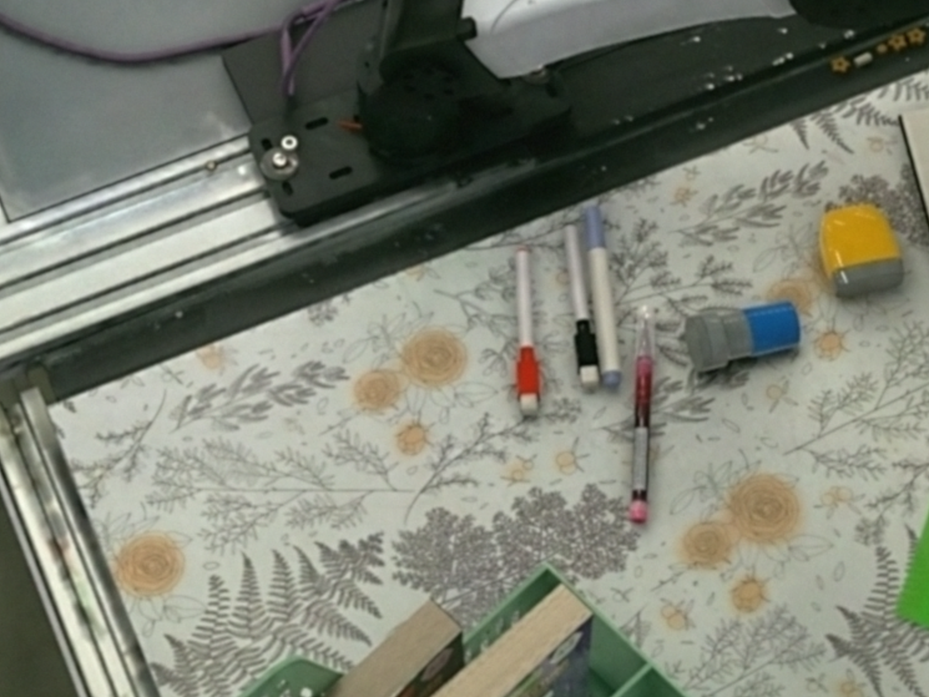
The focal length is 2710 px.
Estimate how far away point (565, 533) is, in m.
1.605
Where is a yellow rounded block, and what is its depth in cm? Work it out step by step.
Pixel: (854, 236)
Opposite edges: (820, 249), (890, 226)
Span in pixels = sqrt((890 - 820)^2 + (249 - 226)^2) = 74 px
Real span ≈ 4.5 cm
Distance = focal length * real span / span in pixels = 2710 * 4.5 / 74 = 164.8 cm
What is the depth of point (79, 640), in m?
1.632
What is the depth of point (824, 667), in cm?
156.1
